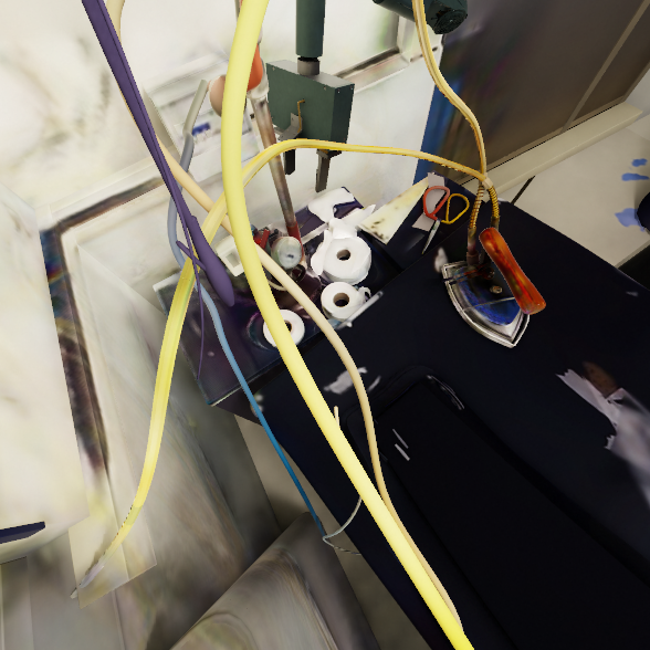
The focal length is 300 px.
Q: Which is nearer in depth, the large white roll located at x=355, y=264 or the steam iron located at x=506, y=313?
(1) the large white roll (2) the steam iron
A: (2) the steam iron
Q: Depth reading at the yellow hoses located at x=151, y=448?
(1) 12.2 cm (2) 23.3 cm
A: (2) 23.3 cm
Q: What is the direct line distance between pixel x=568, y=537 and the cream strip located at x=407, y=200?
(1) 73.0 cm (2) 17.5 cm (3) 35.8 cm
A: (1) 73.0 cm
